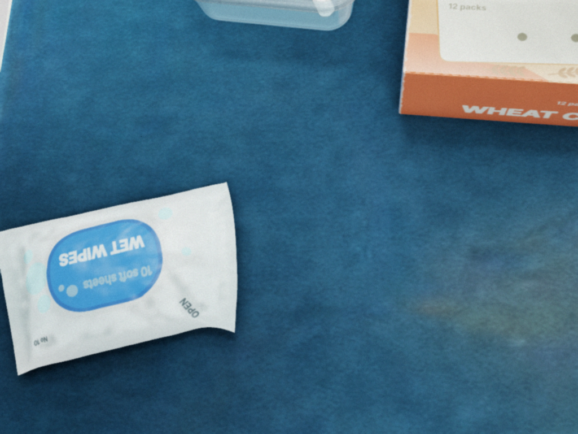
Prompt: Compute the depth of the spot at (433, 17) in camera coordinates. Report lengths in cm. Round it.
Response: about 35 cm

Prompt: Could you work out the distance between the spot at (141, 232) and the spot at (62, 235) (cm)? Round it.
Response: about 5 cm

Prompt: So how far away from us is the spot at (141, 232) in this picture (cm)? Round it.
Response: about 37 cm

Prompt: what depth is the spot at (62, 235) at
Report lengths in cm. Round it.
Response: about 38 cm

Prompt: Depth reading at the spot at (451, 78) (cm)? Round it.
Response: about 34 cm

